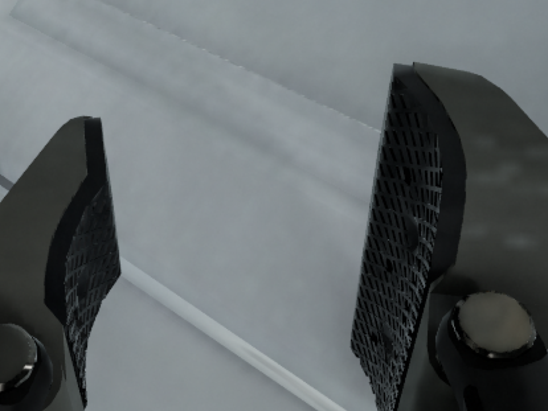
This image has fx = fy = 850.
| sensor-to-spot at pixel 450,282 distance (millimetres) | 91 |
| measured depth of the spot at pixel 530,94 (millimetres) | 160 |
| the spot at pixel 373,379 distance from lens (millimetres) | 136 |
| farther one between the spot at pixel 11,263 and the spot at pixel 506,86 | spot at pixel 506,86 |
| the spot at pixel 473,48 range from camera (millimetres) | 168 |
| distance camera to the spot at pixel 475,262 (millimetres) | 89 |
